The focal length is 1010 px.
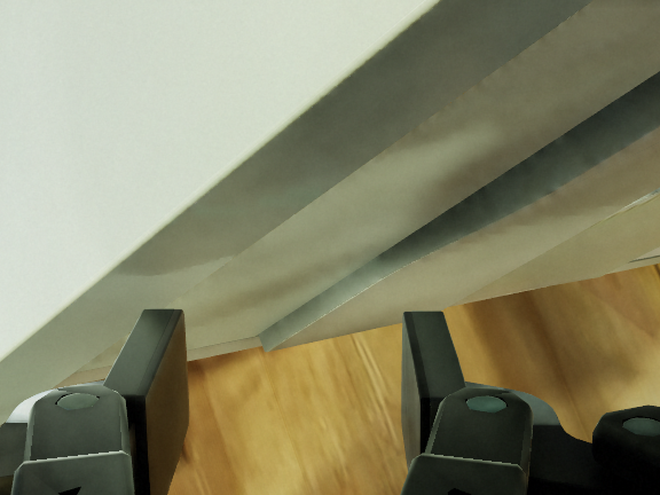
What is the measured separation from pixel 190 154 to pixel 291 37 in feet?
0.099

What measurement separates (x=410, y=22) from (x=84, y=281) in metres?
0.092

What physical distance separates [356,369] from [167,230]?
3.309ft

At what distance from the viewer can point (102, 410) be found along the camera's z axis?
4.92 inches

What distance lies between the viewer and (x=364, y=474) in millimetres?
1180

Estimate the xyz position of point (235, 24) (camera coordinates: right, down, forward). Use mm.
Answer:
(-15, -35, 157)

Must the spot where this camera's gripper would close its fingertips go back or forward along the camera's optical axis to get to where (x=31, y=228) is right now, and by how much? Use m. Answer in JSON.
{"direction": "forward", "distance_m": 0.033}

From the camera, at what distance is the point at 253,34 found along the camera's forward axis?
154 mm

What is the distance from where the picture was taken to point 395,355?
113.0cm

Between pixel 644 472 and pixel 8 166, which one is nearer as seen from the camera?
pixel 644 472

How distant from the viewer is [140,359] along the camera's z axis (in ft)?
0.483

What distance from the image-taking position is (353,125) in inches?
6.36

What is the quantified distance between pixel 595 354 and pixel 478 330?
136 mm

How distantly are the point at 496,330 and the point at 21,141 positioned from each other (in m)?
0.861

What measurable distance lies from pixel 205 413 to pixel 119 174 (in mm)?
1235

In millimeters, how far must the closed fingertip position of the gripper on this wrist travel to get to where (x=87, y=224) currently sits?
50

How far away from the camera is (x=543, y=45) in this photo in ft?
0.718

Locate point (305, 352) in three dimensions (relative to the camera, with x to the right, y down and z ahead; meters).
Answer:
(-0.030, 0.128, 1.235)

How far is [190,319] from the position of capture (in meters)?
0.330

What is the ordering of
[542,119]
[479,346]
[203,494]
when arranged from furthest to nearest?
[203,494], [479,346], [542,119]

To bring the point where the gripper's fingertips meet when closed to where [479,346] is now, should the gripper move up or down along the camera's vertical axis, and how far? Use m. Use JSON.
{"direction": "down", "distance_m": 0.083}

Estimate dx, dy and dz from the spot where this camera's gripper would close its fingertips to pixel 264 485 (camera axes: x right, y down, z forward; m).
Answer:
(-0.079, 0.288, 1.137)

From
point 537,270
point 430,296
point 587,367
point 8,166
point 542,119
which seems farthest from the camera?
point 587,367

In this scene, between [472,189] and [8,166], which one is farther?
[472,189]

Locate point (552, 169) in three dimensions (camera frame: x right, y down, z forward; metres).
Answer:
(0.071, -0.025, 0.321)

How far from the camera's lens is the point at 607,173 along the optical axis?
327 millimetres

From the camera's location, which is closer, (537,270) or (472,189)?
(472,189)
